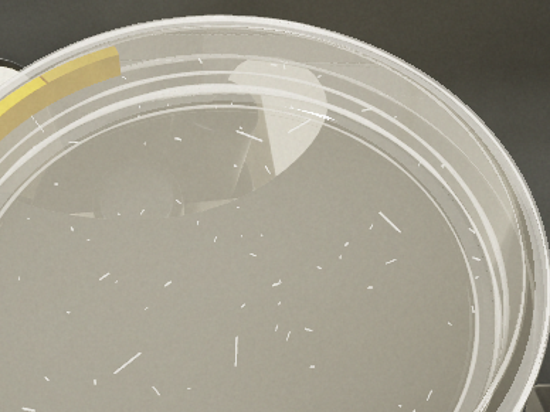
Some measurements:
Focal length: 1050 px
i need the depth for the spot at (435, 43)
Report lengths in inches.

7.9

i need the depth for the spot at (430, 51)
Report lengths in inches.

7.8

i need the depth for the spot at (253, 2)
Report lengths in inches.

8.1

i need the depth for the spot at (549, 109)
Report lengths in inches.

7.5

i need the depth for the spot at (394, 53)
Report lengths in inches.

7.8

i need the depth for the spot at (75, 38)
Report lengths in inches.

7.8

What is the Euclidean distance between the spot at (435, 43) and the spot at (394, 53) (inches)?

0.3

